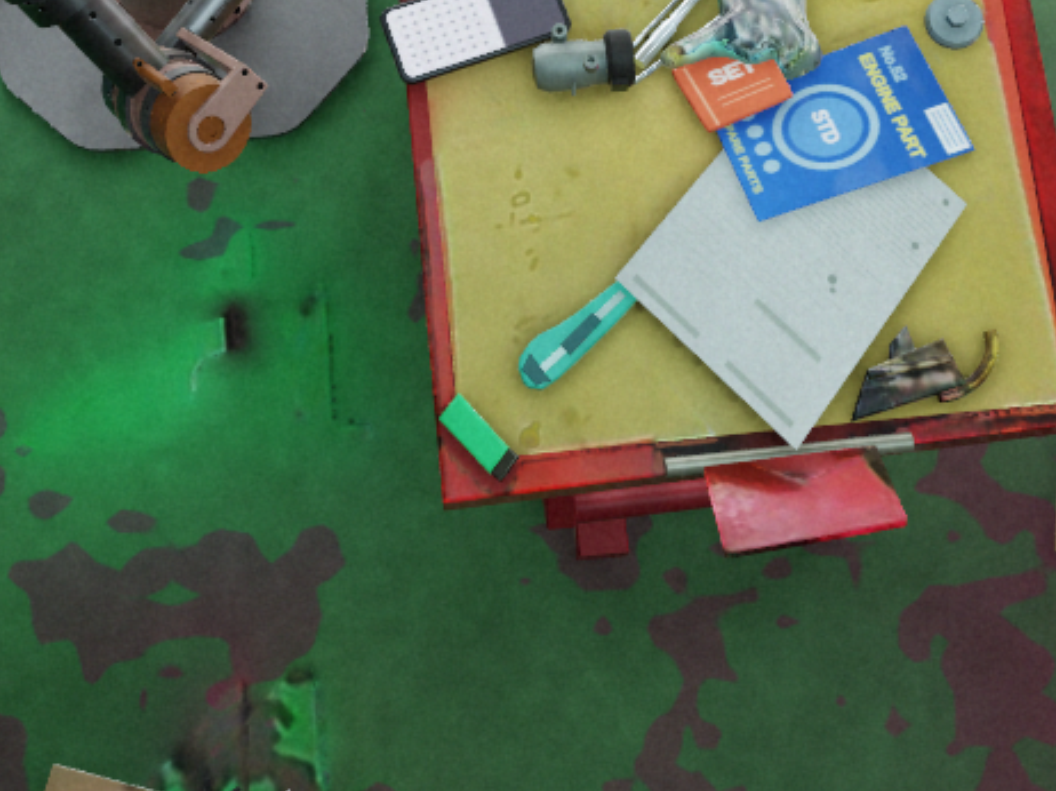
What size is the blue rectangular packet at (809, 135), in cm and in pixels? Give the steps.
Physical size ≈ 21.0 cm
Edge pixels: (731, 164), (941, 87)
Apparent size = √((941 − 731)² + (164 − 87)²) = 224 px
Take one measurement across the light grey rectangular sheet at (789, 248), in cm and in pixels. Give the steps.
Physical size ≈ 20.4 cm
Edge pixels: (702, 175), (882, 325)
Apparent size = √((882 − 702)² + (325 − 175)²) = 234 px
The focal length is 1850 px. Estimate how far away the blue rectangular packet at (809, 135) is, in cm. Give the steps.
Depth = focal length × physical size / apparent size = 1850 × 21.0 / 224 = 173.4 cm
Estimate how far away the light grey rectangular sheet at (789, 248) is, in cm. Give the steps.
Depth = focal length × physical size / apparent size = 1850 × 20.4 / 234 = 161.3 cm
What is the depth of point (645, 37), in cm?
170.5
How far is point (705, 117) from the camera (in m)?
1.661
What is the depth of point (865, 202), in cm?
164.5
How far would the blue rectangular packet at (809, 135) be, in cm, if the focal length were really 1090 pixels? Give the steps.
Depth = focal length × physical size / apparent size = 1090 × 21.0 / 224 = 102.2 cm
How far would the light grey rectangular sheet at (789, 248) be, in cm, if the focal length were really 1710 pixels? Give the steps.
Depth = focal length × physical size / apparent size = 1710 × 20.4 / 234 = 149.1 cm
